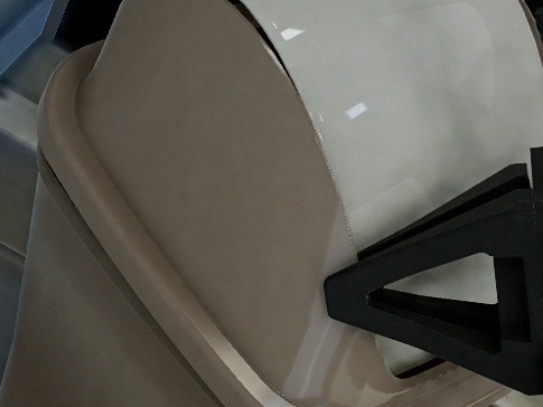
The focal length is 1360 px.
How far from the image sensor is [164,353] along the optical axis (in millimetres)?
512

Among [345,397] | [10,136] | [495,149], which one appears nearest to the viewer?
[345,397]

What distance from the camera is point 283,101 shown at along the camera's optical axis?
0.466m

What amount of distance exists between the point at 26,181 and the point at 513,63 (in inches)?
14.59

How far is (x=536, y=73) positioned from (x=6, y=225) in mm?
406

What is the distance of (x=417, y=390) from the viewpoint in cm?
50.6

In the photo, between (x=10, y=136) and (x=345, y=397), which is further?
(x=10, y=136)

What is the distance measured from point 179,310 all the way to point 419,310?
0.086 metres

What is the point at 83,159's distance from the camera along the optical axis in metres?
0.515

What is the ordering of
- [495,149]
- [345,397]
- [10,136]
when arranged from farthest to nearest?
[10,136]
[495,149]
[345,397]

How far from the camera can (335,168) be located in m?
0.471

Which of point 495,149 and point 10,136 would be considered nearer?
point 495,149

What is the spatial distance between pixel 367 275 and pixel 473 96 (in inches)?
3.78

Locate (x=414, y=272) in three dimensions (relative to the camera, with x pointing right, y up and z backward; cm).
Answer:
(4.8, -2.3, -45.4)

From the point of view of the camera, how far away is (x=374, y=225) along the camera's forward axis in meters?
0.482

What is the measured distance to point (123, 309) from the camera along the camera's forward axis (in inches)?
20.55

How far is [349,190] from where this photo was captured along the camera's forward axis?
18.68 inches

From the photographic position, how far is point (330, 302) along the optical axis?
46.9cm

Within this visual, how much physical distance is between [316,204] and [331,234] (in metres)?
0.012

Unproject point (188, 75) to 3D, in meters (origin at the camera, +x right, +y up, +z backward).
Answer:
(-0.030, 0.046, -0.486)

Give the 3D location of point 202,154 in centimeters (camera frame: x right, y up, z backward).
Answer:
(-2.5, 1.7, -48.4)
